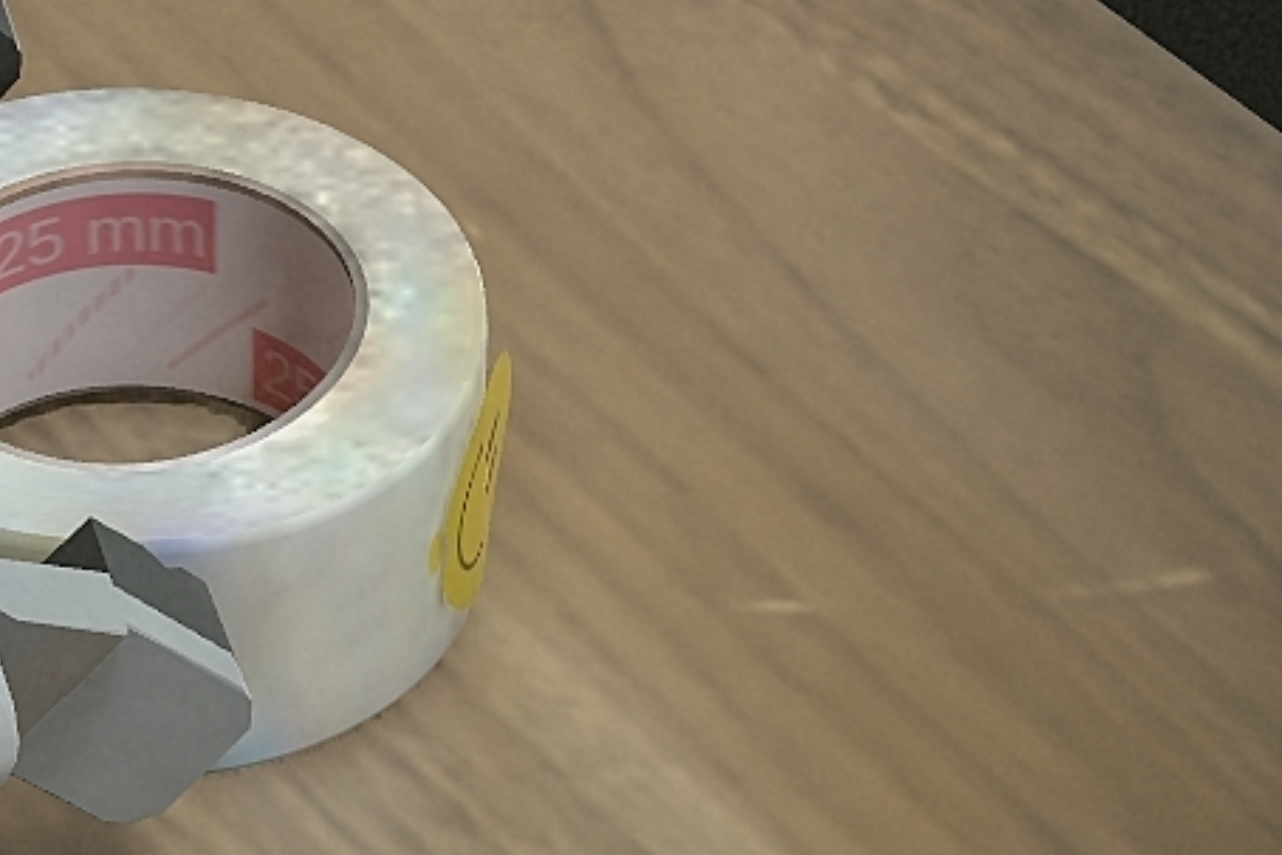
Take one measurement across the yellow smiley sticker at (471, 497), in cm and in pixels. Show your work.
Actual span ≈ 2.2 cm
Opposite edges: (455, 609), (489, 381)
Span in the image = sqrt((489 - 455)^2 + (609 - 381)^2) = 231 px
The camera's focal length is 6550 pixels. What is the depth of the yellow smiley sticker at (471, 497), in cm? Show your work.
Depth = focal length * actual span / span in the image = 6550 * 2.2 / 231 = 62.4 cm
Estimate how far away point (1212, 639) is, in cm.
60.8
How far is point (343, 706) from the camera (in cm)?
59.5
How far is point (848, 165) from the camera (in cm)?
66.4
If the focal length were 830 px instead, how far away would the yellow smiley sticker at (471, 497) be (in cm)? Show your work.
Depth = focal length * actual span / span in the image = 830 * 2.2 / 231 = 7.9 cm
